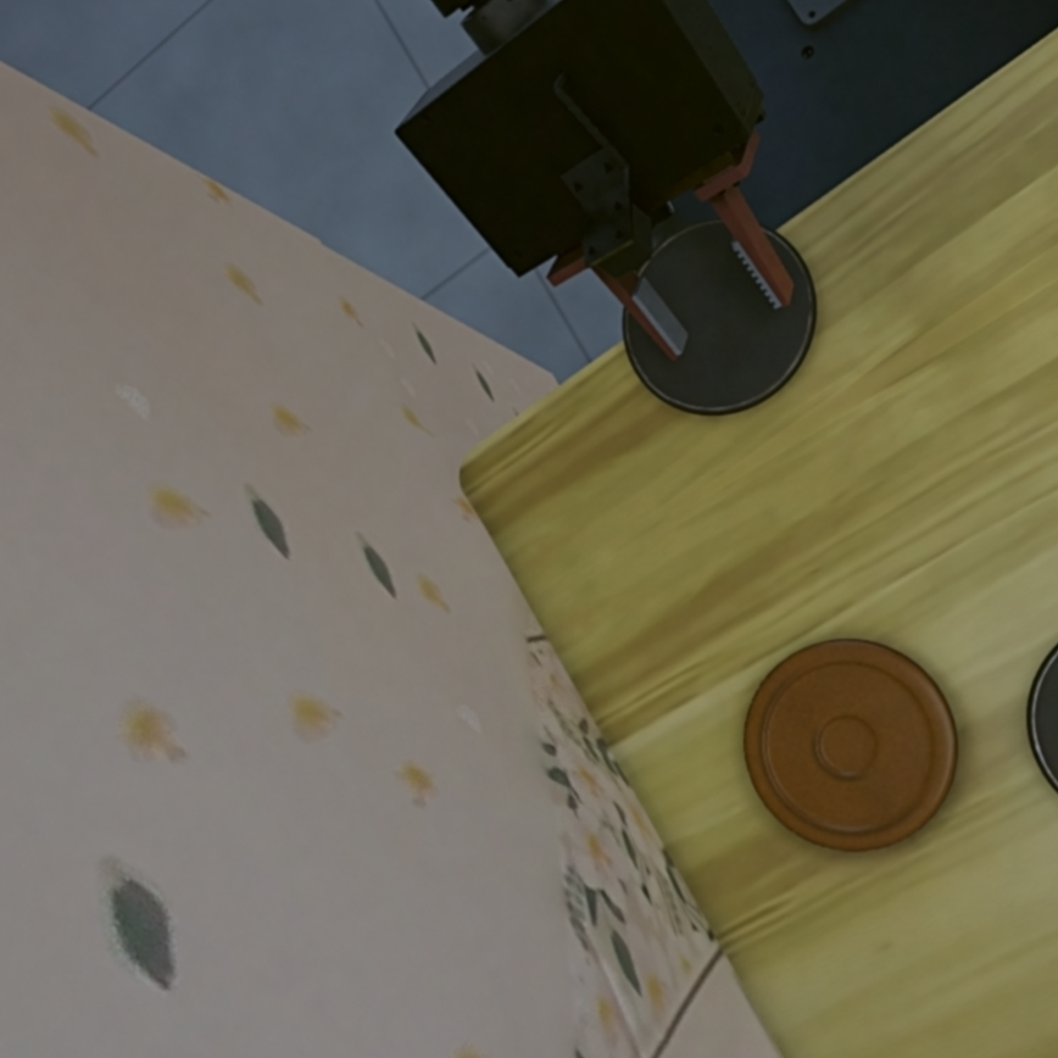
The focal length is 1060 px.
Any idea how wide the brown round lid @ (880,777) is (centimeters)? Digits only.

11.1

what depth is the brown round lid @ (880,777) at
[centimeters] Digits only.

55.1

